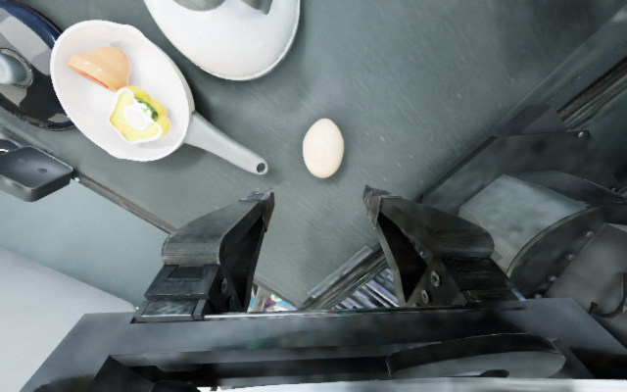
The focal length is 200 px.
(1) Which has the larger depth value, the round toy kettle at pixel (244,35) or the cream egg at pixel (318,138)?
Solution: The cream egg
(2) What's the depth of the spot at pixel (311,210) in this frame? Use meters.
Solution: 0.279 metres
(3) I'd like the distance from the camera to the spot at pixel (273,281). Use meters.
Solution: 0.333 metres
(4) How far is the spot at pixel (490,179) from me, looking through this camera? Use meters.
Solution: 0.218 metres
